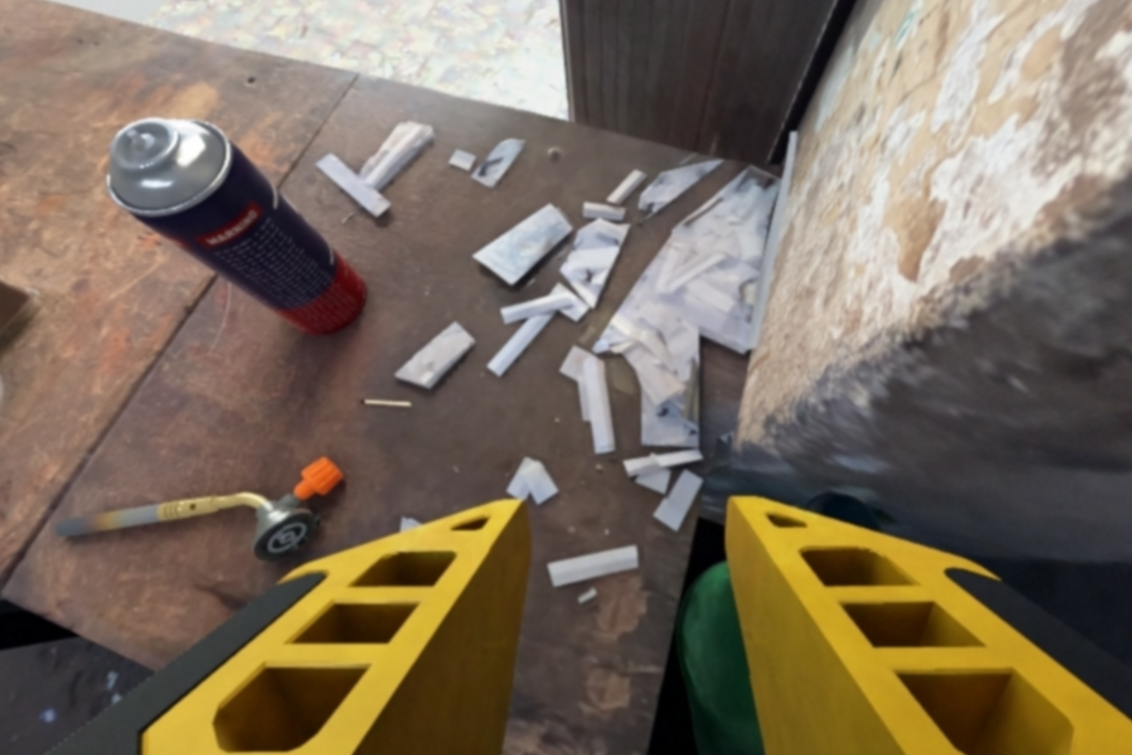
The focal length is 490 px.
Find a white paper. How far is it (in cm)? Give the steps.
Position in the image: (518, 241)
Opposite edges: (492, 270), (557, 210)
Apparent span = sqrt((557 - 492)^2 + (270 - 210)^2) = 88 px
Actual span ≈ 7.7 cm
Depth = focal length * actual span / apparent span = 490 * 7.7 / 88 = 42.9 cm
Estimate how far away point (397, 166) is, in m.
0.454
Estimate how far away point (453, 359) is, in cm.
38.8
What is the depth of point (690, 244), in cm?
41.1
